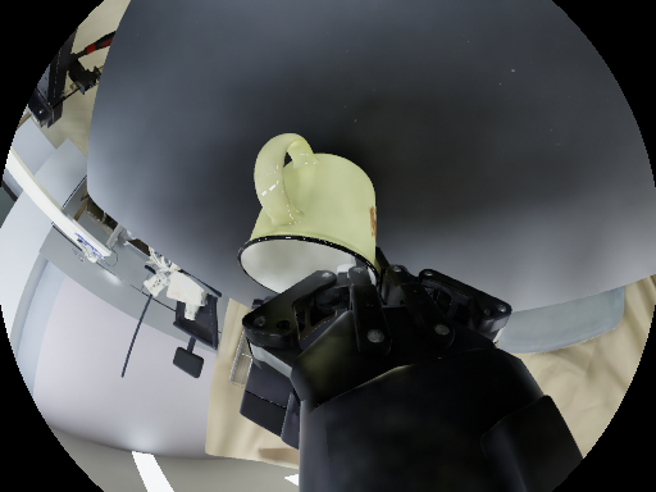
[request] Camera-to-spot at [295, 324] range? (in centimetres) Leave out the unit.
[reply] 8.5
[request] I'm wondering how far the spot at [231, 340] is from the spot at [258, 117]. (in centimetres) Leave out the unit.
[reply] 84.4
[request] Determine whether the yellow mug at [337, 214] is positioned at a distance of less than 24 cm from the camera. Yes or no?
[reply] yes
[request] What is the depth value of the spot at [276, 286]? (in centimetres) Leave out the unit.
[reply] 18.2
